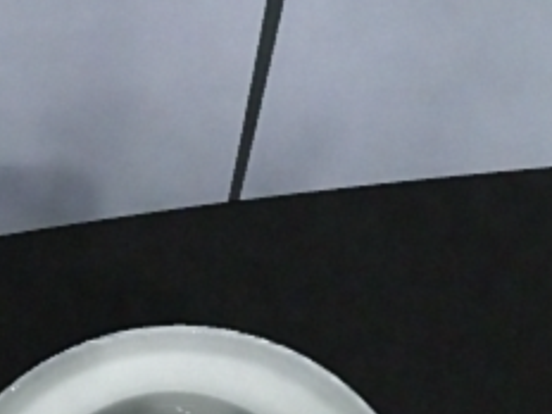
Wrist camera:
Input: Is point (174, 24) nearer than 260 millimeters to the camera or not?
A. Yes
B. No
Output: A.
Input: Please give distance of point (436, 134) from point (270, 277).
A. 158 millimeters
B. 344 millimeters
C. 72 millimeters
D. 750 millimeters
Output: C.
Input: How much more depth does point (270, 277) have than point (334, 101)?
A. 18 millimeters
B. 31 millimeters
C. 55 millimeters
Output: B.
